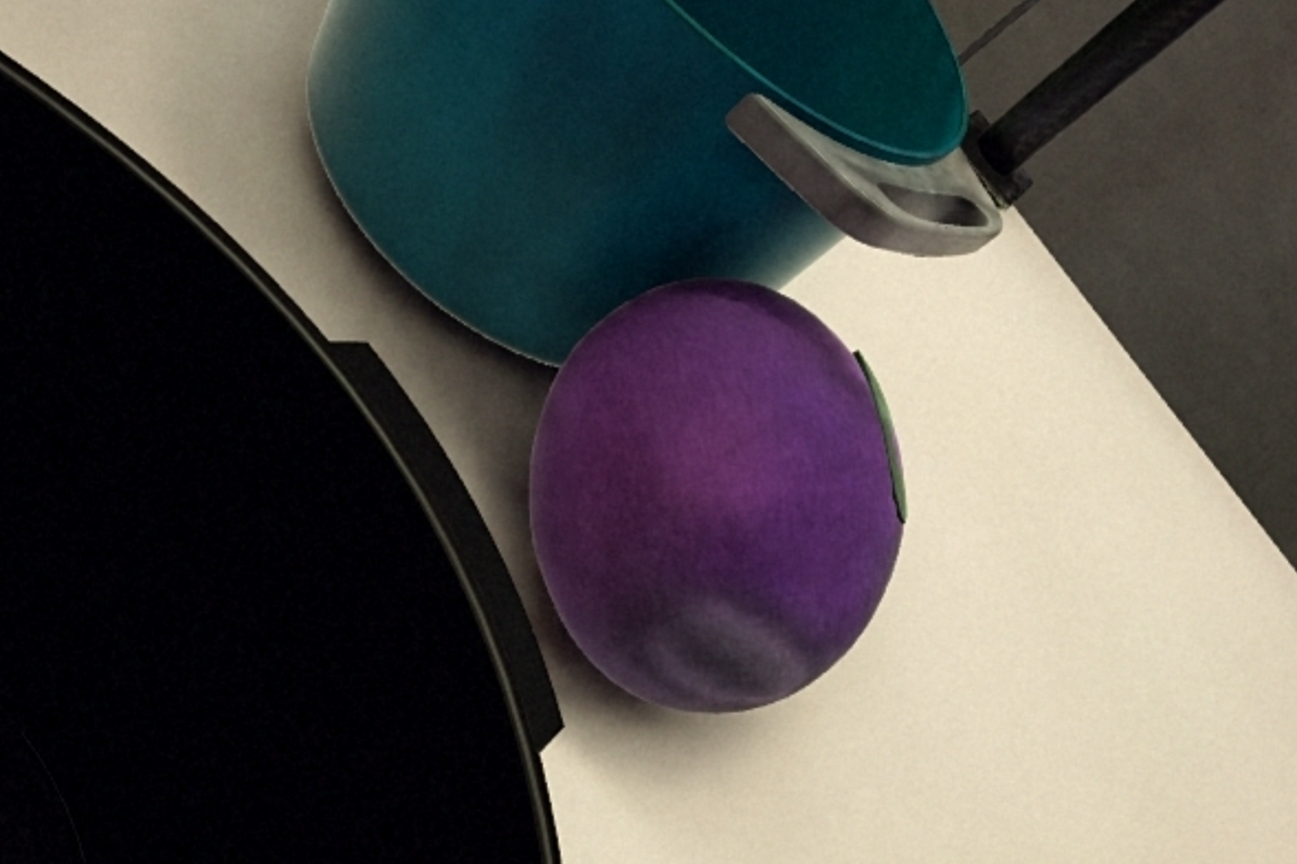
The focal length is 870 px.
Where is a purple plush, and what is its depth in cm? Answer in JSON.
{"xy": [680, 533], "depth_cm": 12.8}
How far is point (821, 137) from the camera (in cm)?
13.0
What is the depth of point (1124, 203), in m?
0.798
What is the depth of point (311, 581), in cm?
6.5
